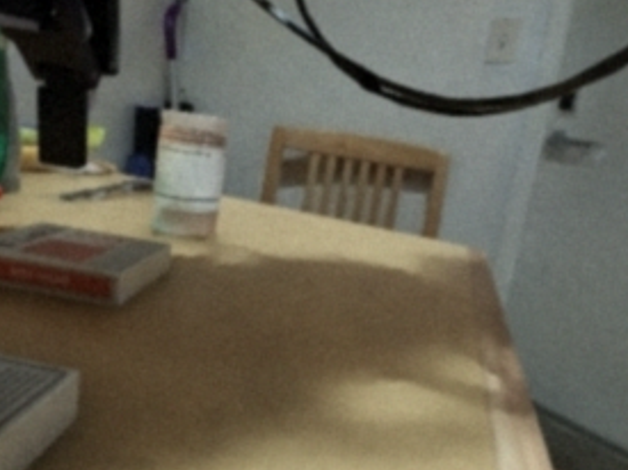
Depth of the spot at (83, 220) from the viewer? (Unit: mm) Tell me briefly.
Roughly 389 millimetres.

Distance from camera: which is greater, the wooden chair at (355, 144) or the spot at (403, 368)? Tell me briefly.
Looks like the wooden chair at (355, 144).

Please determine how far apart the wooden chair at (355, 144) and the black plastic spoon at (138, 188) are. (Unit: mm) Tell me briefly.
About 747 millimetres apart.

